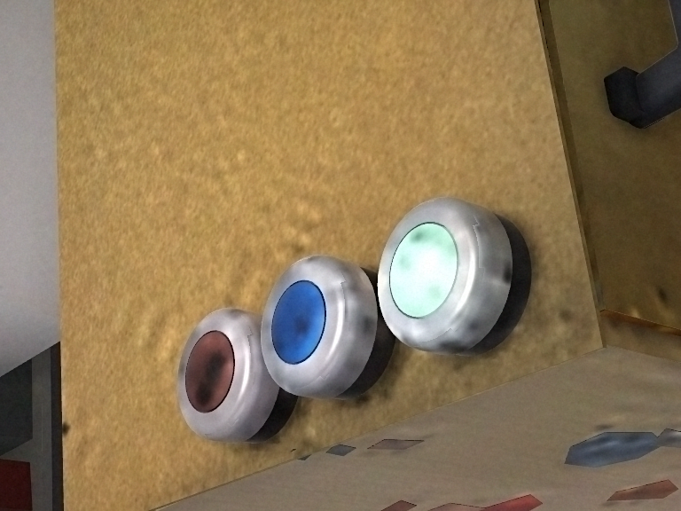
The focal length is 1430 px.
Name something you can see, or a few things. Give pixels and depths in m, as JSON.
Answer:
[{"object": "blue button lens", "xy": [300, 307], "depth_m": 0.718}, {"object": "silver button", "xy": [471, 302], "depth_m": 0.635}, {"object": "red button lens", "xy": [210, 378], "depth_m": 0.764}, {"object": "light green button lens", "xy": [418, 282], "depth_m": 0.655}]

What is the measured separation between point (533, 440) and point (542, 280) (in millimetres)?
167

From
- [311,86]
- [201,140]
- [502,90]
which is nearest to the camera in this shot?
[502,90]

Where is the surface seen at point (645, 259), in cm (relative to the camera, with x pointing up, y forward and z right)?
(-0.2, 69.2, 14.8)

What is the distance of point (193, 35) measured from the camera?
923 mm

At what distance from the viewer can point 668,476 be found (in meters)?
0.90

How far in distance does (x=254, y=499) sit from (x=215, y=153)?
21.1cm

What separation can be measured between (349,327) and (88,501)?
0.964ft

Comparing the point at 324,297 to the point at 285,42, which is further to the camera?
the point at 285,42

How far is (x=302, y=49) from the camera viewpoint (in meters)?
0.83

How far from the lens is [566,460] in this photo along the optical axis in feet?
2.75

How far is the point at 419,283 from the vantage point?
2.148 ft

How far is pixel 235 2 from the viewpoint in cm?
89.3

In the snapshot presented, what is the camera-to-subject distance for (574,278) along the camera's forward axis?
0.64 m

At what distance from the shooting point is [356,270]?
718 millimetres

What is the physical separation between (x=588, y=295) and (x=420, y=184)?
13.1 cm

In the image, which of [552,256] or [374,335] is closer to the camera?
[552,256]

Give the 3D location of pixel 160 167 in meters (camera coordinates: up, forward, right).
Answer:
(0.057, 0.921, -0.116)
